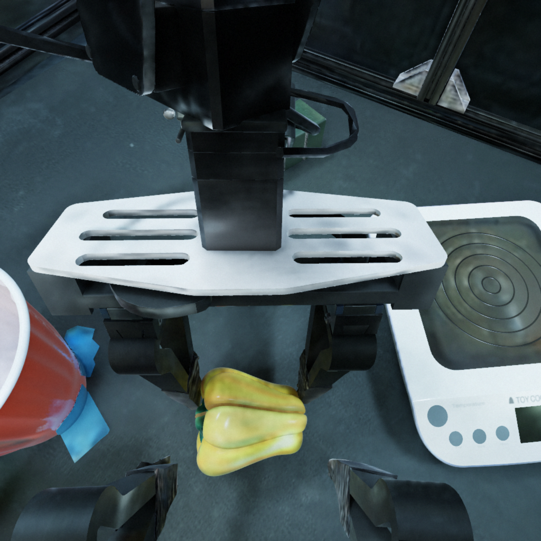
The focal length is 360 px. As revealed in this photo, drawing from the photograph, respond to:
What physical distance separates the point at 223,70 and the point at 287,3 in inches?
0.96

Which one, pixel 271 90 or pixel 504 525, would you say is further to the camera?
pixel 504 525

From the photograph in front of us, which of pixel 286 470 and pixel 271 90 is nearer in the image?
pixel 271 90

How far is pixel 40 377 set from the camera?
0.570ft

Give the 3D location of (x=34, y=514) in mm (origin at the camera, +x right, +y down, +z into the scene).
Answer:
(-62, 64, 94)

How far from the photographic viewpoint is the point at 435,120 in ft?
1.235

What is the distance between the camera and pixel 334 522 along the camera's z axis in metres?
0.218

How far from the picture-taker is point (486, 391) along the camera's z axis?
223mm

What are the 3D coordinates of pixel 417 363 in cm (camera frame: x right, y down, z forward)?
(9.4, 5.9, 23.0)

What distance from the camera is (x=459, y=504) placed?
0.312 ft

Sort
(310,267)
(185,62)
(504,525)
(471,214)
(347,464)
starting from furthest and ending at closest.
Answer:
1. (471,214)
2. (504,525)
3. (347,464)
4. (310,267)
5. (185,62)

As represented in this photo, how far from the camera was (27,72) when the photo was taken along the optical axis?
0.403 metres

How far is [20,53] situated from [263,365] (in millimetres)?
446

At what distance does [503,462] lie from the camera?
21.6cm

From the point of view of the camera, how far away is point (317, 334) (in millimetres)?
192

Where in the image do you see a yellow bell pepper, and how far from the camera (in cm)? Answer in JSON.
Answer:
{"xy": [220, 442], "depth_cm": 17.2}

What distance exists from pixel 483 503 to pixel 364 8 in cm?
42.1

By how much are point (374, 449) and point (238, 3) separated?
24.9 centimetres
